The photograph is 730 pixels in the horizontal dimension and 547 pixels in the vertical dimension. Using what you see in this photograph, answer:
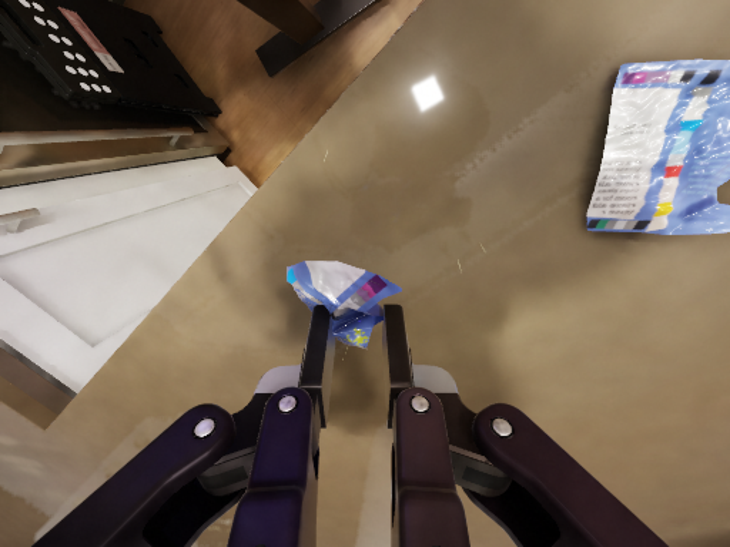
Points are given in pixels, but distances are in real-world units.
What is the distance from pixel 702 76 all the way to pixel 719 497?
0.303 metres

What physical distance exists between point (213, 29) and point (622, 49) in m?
1.189

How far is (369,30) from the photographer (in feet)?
2.926

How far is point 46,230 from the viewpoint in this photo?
1.567 ft

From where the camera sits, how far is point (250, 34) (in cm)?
94.2

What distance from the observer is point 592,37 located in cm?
13.6

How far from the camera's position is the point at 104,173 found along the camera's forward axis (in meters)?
0.656

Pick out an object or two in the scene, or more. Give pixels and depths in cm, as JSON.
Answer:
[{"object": "black panel", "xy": [131, 56], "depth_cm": 79.8}, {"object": "blue wrapper", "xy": [345, 284], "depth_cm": 10.2}]

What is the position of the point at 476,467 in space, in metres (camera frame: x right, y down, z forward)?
(0.026, 0.046, 0.074)

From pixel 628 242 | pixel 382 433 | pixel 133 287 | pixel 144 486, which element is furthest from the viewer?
pixel 133 287

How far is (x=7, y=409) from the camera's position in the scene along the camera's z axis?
1.117 ft

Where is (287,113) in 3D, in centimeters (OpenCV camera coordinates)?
(-25.4, -52.5, 101.9)

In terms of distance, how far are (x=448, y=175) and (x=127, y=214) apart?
66.6 cm

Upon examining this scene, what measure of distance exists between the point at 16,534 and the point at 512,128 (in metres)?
0.865

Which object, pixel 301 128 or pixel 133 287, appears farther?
pixel 301 128

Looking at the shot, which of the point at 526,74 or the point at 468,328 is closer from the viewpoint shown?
the point at 526,74

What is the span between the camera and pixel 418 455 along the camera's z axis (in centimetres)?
6.7

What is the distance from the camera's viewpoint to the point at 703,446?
21.9cm
